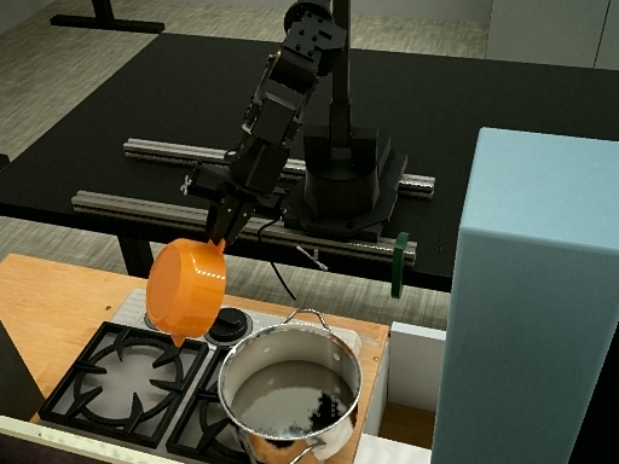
Is the distance from the camera to the orange pot at 191,294 greater than the distance to the silver metal pot at 295,415?
no

does the camera sit more than 40 centimeters from pixel 324,421
yes

I need the actual distance from the silver metal pot at 295,415 to the orange pot at 191,294, not the on-screen one. Use centimeters. A rough figure will do. Answer in a sentence.
In the real scene, the silver metal pot at 295,415 and the orange pot at 191,294 are separated by 18 centimeters, point to point.

From the camera, how far is pixel 102,177 (centimeters)? A rough figure will do. Tell me briefly.
Pixel 102,177 lies at roughly 114 centimeters from the camera.

in the picture how much farther away pixel 410,56 is than pixel 260,322
Use centimeters. A rough figure will do. Tell me briefly.
The range offset of pixel 410,56 beyond pixel 260,322 is 65 centimeters.

What's the depth to pixel 395,57 (centimeters)? A rough figure will do. Tell me briefly.
The camera sees pixel 395,57 at a depth of 146 centimeters.

How long would a straight line from pixel 122,375 to pixel 102,177 be (centimeters)? A rough figure will do. Answer in a sentence.
A string stretched from pixel 122,375 to pixel 102,177 would measure 48 centimeters.

